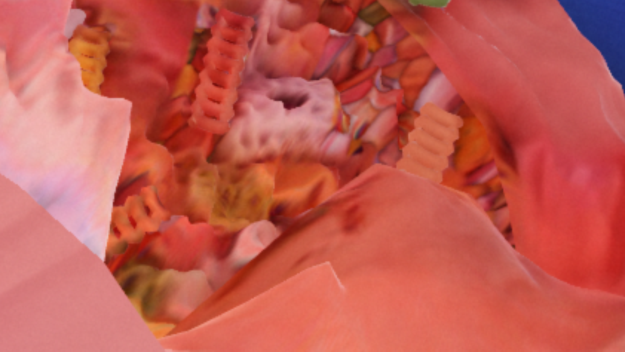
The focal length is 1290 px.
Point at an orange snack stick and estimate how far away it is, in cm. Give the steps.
Location: (429, 146)
Edges: (409, 133), (454, 151)
Size in pixels = sqrt((454 - 409)^2 + (151 - 133)^2) = 48 px
Real size: about 1.5 cm
Depth = focal length * real size / size in pixels = 1290 * 1.5 / 48 = 40.3 cm
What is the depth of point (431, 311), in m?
0.300
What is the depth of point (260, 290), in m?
0.328
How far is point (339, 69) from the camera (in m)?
0.455
